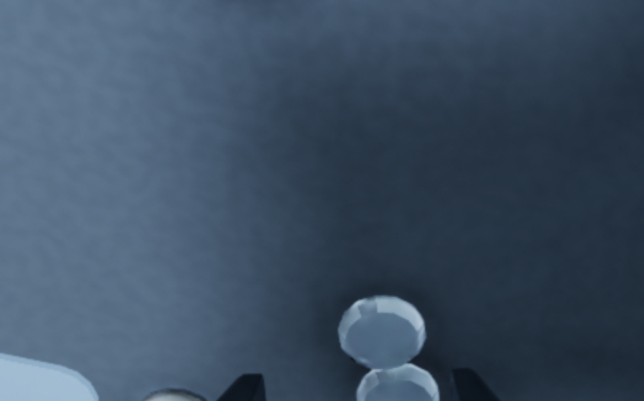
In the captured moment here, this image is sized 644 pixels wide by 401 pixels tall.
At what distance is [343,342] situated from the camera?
132 mm

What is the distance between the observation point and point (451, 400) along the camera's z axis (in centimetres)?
11.1

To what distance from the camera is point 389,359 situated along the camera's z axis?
0.435 ft

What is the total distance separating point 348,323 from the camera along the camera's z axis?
13.0 centimetres

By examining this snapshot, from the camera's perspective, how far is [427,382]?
0.136 m

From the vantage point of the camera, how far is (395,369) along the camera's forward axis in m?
0.135

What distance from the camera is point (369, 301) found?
0.129 m

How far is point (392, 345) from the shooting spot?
0.131 metres

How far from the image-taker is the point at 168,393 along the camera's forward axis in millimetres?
142
